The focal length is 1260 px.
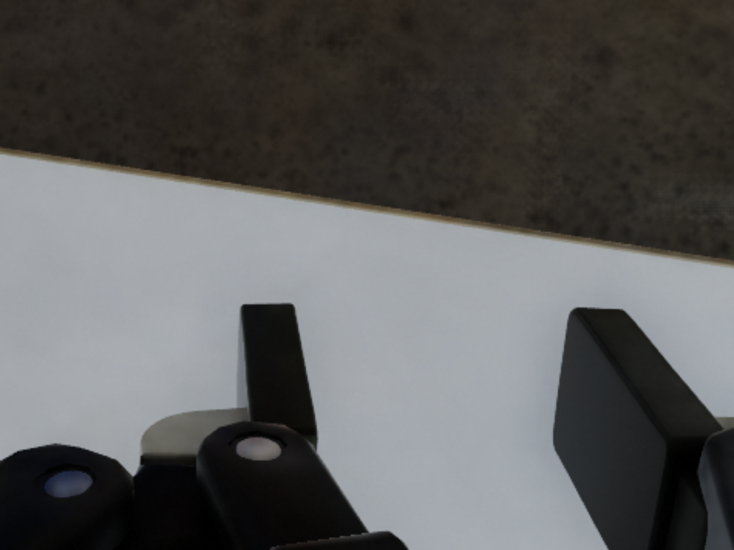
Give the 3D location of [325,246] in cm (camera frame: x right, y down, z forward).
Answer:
(-0.7, -0.5, 21.6)

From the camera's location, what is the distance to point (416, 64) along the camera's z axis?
0.616 metres

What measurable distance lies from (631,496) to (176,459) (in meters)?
0.053

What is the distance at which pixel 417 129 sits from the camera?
0.615 m

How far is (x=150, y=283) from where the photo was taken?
0.718ft

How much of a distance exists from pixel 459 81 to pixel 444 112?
0.054ft

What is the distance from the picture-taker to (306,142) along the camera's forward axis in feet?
2.032

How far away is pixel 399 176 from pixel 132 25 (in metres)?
0.156

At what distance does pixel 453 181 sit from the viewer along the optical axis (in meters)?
0.613

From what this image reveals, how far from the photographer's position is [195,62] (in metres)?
0.625

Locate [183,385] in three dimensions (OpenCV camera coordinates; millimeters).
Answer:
(-32, 19, 218)

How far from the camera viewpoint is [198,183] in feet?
0.717

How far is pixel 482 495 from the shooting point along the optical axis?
0.212 m

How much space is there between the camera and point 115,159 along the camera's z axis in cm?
62.7

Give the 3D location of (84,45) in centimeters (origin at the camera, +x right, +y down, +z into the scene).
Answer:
(-14.4, -11.7, 63.0)
